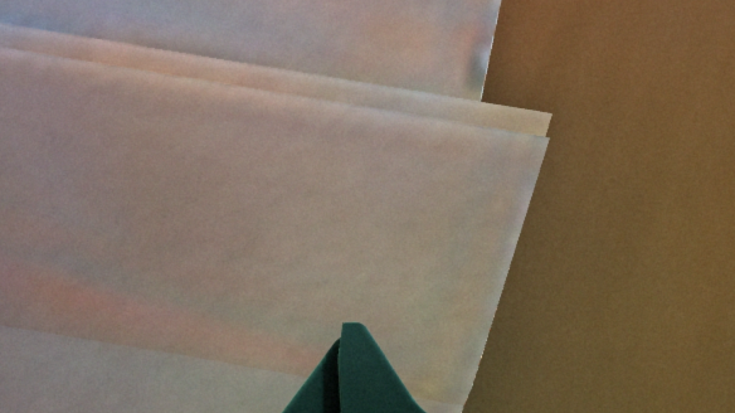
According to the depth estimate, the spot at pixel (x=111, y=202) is 14.0 cm from the camera.
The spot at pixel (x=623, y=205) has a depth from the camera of 20.1 cm.
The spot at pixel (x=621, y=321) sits 20.3 cm from the camera.
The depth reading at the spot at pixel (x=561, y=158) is 20.1 cm.
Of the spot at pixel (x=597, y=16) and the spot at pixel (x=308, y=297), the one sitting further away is the spot at pixel (x=597, y=16).
